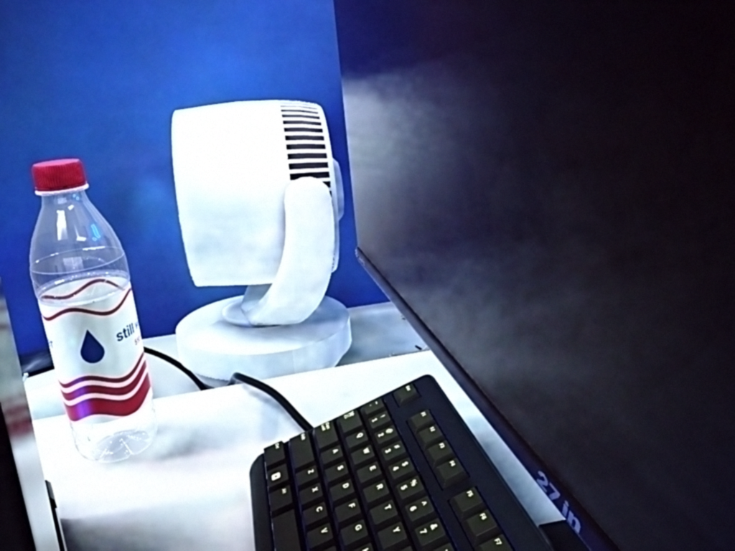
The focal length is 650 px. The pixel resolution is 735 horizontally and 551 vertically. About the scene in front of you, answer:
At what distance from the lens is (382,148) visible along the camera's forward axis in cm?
37.2

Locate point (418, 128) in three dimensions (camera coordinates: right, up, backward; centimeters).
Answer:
(2.4, 6.8, -30.0)

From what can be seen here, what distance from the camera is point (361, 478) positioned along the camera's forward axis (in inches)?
15.53

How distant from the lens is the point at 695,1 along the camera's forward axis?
0.403 feet

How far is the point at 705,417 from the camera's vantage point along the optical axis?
0.454 feet

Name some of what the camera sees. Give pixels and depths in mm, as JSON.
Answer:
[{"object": "clear water bottle", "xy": [100, 325], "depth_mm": 460}, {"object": "white fan", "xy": [241, 179], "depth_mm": 621}]

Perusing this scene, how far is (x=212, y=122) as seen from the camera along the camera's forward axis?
643mm

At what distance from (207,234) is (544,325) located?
1.558ft

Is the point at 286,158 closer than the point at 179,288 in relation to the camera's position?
Yes

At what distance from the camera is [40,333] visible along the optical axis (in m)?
0.83

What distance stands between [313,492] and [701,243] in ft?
1.04

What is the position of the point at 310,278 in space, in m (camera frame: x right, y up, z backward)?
(-0.057, -0.003, -0.646)

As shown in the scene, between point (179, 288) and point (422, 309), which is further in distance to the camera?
point (179, 288)

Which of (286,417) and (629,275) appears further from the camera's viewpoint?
(286,417)

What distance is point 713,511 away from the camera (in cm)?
14.1

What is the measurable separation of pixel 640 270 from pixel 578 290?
0.03 m

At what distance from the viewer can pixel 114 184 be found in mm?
799

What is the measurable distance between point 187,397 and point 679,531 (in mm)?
499
